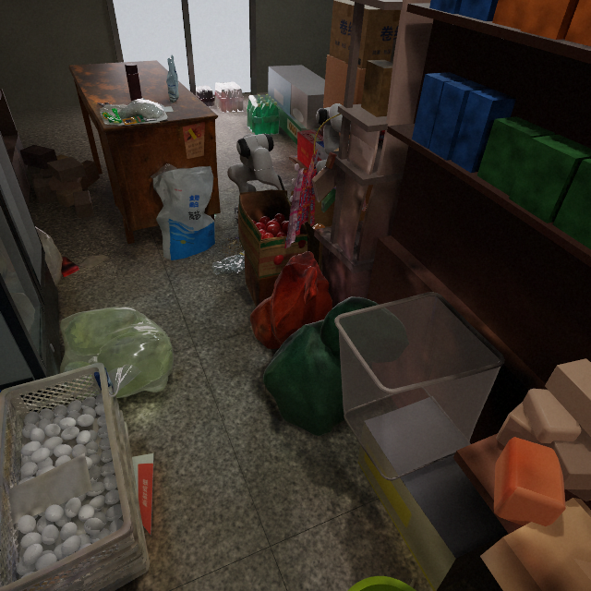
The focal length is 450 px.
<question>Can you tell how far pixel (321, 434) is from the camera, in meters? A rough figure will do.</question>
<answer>roughly 1.8 m</answer>
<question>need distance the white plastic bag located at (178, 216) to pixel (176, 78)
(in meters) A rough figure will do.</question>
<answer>roughly 0.8 m</answer>
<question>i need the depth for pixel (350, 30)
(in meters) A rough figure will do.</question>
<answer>roughly 3.1 m</answer>
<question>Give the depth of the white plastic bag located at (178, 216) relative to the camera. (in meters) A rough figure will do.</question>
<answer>roughly 2.6 m</answer>
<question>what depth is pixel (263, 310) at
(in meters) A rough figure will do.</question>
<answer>roughly 2.1 m</answer>
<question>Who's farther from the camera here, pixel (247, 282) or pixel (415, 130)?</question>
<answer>pixel (247, 282)</answer>
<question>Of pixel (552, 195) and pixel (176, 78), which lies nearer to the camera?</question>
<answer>pixel (552, 195)</answer>
